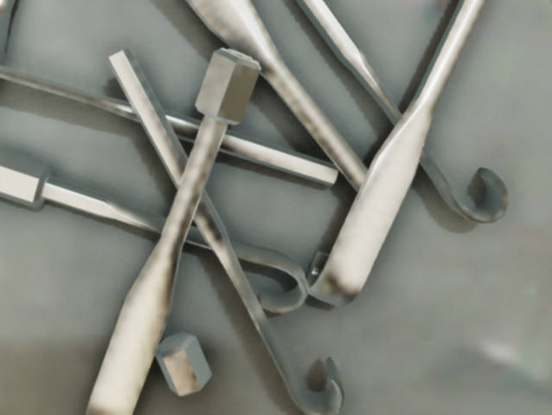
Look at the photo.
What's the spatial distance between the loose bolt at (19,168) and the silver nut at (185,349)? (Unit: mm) Approx. 56 mm.
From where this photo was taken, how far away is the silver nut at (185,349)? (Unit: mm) Approx. 146 mm.
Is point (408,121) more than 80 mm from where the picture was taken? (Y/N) Y.
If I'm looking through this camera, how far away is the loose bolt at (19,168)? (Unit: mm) Approx. 134 mm.
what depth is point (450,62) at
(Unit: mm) Approx. 132 mm.
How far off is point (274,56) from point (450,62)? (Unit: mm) Approx. 38 mm.
